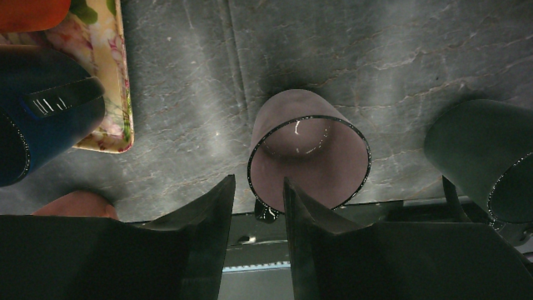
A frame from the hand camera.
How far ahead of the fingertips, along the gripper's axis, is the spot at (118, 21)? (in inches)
About 4 in along the axis.
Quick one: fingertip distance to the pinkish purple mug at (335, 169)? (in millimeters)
Something like 89 mm.
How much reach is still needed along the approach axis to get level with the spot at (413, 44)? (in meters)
Estimated 0.12 m.
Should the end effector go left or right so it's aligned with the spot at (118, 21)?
Looks like left.
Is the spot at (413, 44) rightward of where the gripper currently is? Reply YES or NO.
YES
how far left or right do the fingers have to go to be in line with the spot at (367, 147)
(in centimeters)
Estimate: 7 cm right.
